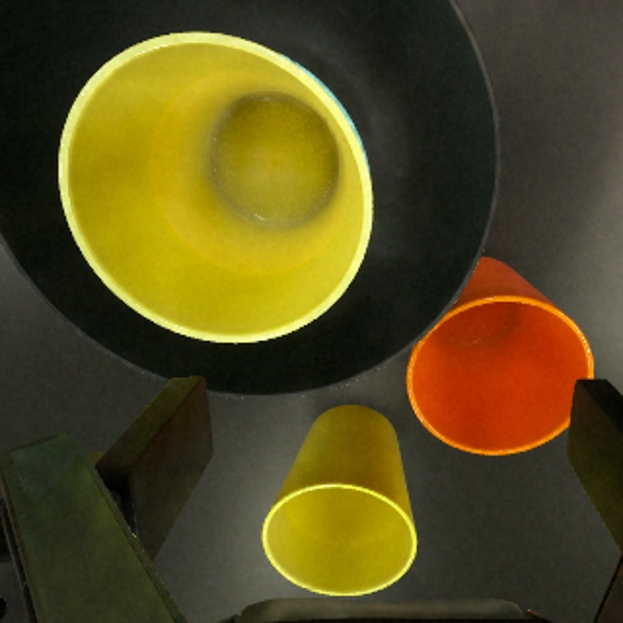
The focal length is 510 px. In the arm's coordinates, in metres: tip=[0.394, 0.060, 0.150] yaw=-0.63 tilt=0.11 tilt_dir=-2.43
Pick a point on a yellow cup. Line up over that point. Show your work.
Yellow cup: at (368, 534)
Where the gripper would land: (394, 261)
Offset right in the image ≈ -0.014 m
Offset up in the image ≈ -0.167 m
Image right, in the arm's axes = (cos(yaw), sin(yaw)) = (cos(-0.63), sin(-0.63)) = (0.808, -0.589)
Image up, in the arm's axes = (-sin(yaw), cos(yaw)) = (0.589, 0.808)
Move = offset right * image right + offset up * image up = -0.014 * (0.808, -0.589) + (-0.167) * (0.589, 0.808) = (-0.110, -0.127) m
Target = tip + move = (0.394, 0.060) + (-0.110, -0.127) = (0.284, -0.067) m
Distance to move = sqrt((-0.110)^2 + (-0.127)^2) = 0.168 m
Lined up before the move (within 0.02 m)? 0.168 >= 0.02, so no
